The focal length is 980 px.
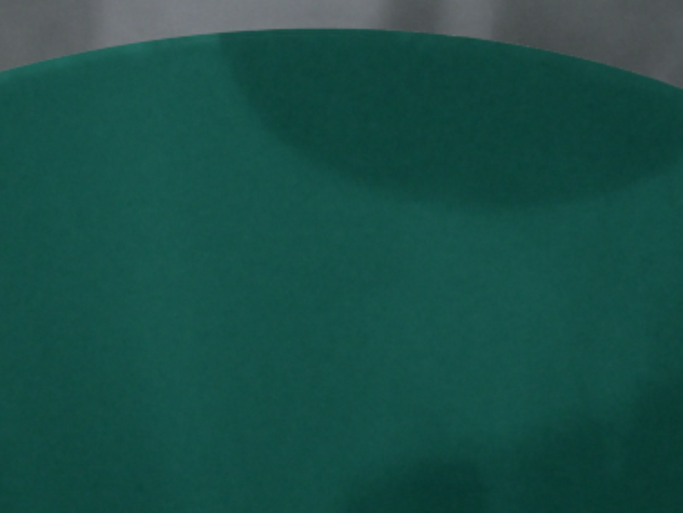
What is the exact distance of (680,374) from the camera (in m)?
0.08

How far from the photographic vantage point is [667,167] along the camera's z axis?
7.9cm

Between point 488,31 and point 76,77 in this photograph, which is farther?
point 488,31

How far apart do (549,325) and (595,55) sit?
0.162 feet

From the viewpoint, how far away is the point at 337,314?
10.4cm

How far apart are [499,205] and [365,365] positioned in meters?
0.03

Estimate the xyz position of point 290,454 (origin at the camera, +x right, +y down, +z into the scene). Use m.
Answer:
(-0.006, 0.023, 0.113)

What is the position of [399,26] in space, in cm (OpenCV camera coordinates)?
(0.8, -3.2, 13.6)

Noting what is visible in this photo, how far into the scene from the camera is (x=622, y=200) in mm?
83

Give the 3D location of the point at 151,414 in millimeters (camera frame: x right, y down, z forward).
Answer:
(-21, 17, 106)

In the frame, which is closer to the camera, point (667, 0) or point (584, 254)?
point (584, 254)

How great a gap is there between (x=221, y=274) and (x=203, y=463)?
0.02 metres

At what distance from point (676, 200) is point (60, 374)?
60 mm

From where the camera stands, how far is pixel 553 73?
0.276 feet

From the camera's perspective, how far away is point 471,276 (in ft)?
0.32

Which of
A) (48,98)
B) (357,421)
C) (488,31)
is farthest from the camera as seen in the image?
(488,31)

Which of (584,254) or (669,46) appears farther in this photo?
(669,46)

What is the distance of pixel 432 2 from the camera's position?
0.13 m

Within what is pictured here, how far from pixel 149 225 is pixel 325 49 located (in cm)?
2.4

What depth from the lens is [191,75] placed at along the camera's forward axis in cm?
9.2

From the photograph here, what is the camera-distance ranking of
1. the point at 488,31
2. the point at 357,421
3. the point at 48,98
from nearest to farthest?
the point at 48,98
the point at 357,421
the point at 488,31

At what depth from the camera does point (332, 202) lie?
98 mm
